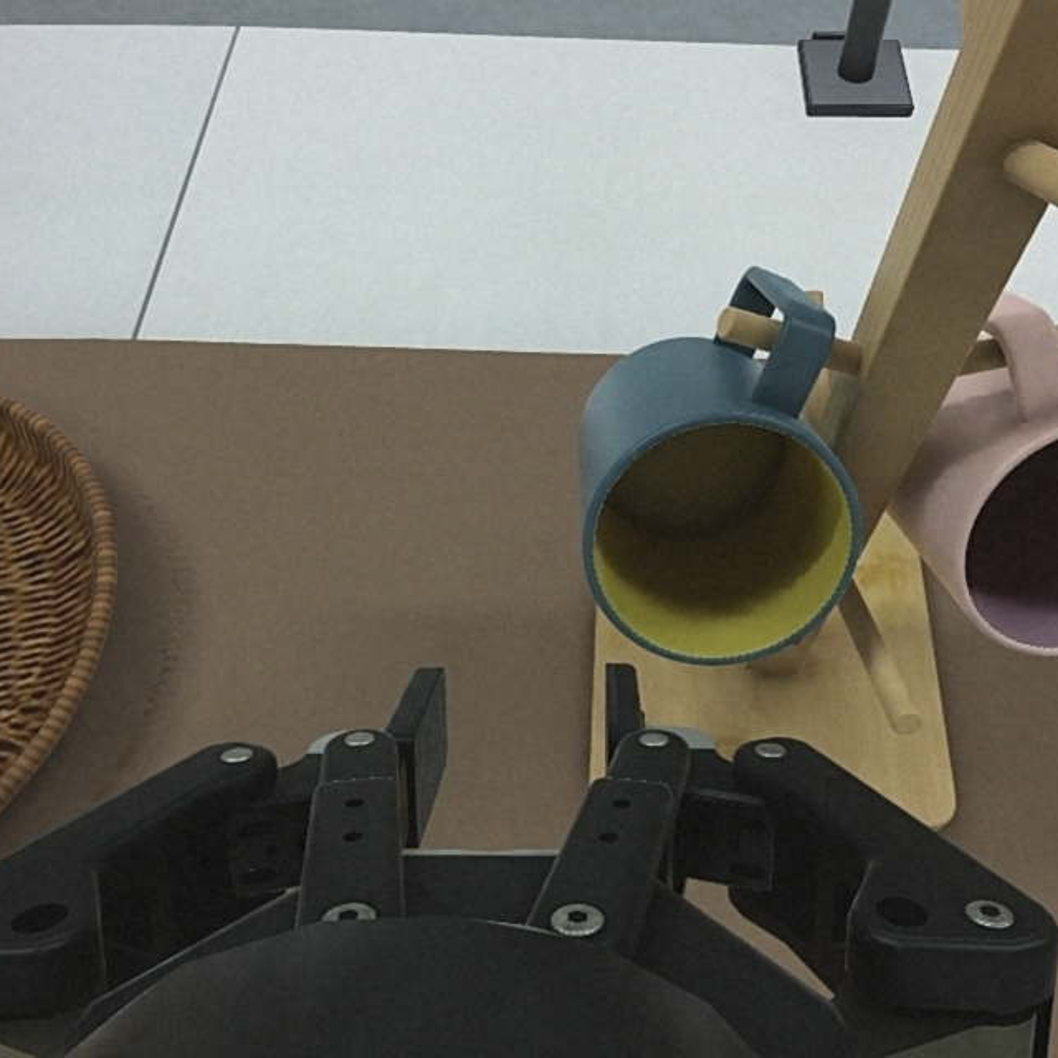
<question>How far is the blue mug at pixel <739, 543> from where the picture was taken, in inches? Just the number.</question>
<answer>14.2</answer>
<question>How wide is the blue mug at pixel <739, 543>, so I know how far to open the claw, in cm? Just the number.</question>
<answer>7.5</answer>
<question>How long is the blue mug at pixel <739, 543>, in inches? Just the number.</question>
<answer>4.3</answer>
